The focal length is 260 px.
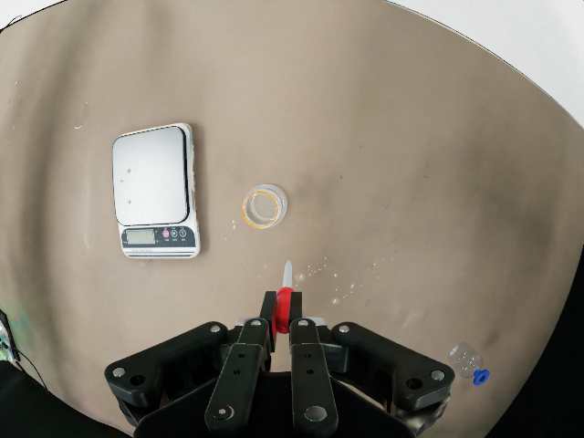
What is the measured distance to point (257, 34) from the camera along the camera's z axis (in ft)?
1.13

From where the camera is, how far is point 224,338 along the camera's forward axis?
0.342 feet

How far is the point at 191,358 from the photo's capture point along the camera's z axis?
0.10 metres

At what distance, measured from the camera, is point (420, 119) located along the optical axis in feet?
1.19

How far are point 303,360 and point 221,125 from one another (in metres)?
0.36

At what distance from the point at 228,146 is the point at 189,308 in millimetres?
276

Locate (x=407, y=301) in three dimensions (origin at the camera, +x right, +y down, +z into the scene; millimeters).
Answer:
(199, 142, 402)

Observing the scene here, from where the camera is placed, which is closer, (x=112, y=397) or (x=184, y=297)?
(x=184, y=297)

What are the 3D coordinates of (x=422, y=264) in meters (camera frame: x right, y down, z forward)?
(0.217, 0.076, 0.393)

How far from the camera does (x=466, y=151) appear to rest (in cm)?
36.8

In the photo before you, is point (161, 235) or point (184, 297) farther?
point (184, 297)

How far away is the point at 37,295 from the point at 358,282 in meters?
0.75

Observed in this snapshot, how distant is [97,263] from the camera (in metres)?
0.39

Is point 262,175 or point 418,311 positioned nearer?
point 262,175

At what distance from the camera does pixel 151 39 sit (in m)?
0.34

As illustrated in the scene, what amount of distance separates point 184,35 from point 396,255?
514mm

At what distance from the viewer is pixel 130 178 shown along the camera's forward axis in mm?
341

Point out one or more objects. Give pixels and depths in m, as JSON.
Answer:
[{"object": "electronic balance", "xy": [148, 200], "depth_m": 0.346}, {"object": "clear glass bottle", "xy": [265, 206], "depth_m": 0.375}]
